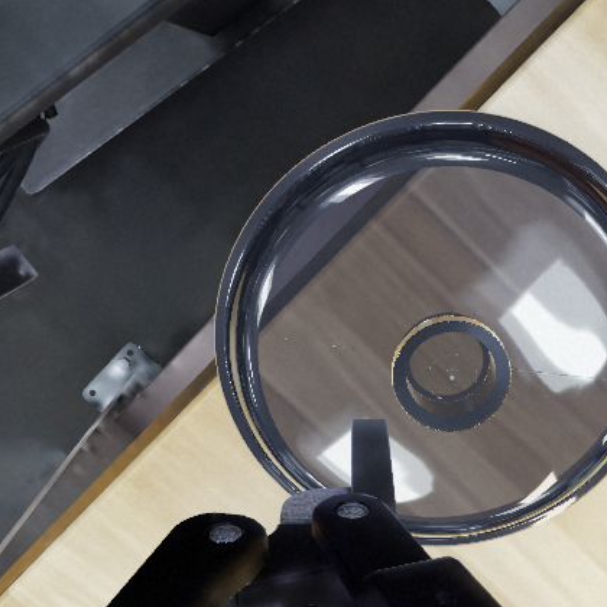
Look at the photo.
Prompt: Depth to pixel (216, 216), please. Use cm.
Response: 97.0 cm.

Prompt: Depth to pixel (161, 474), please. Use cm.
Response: 24.0 cm.

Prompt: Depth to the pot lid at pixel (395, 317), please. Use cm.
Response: 20.6 cm.

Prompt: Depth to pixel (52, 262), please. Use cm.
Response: 99.6 cm.

